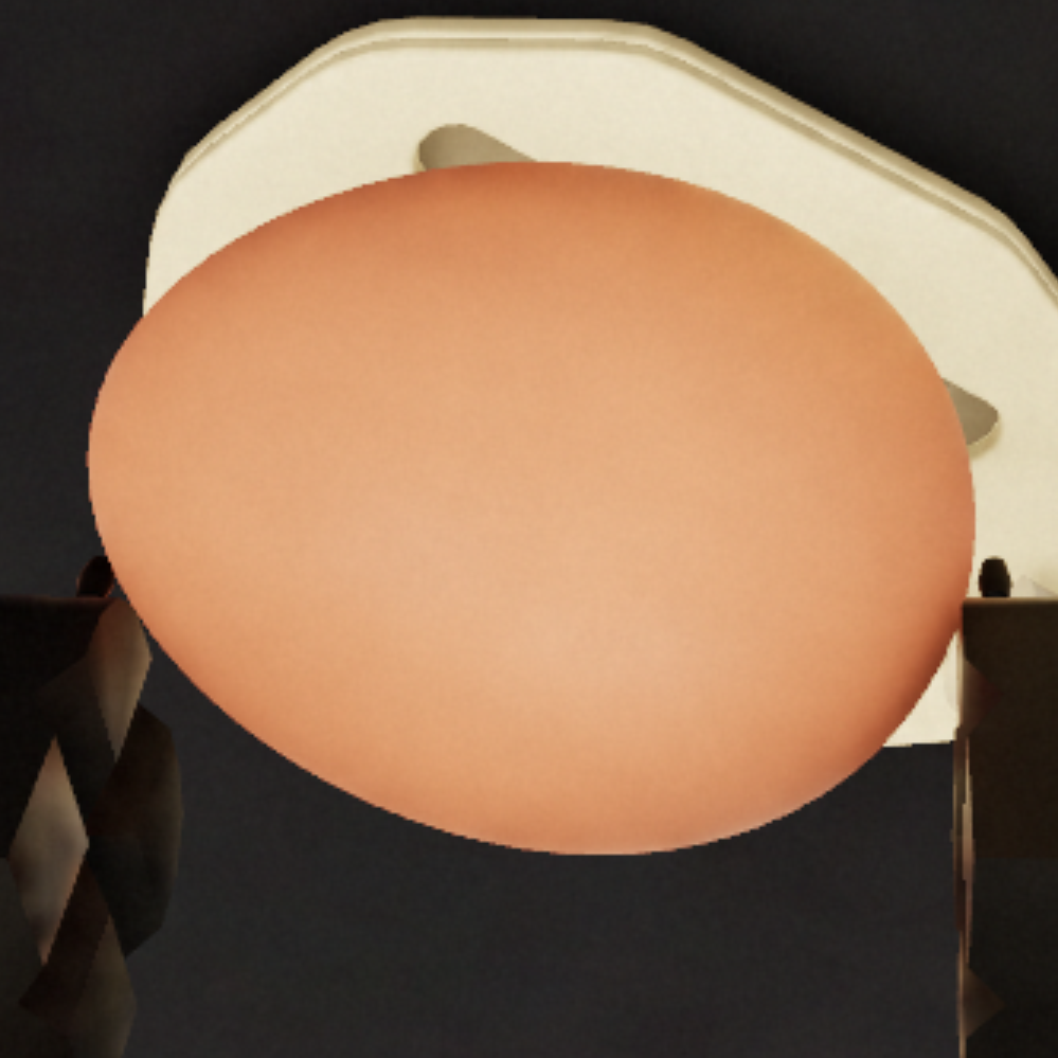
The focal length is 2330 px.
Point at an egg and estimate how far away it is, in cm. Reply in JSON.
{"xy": [637, 389], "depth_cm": 9.1}
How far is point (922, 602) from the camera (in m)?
0.098
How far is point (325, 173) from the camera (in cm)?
17.5
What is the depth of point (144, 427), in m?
0.096
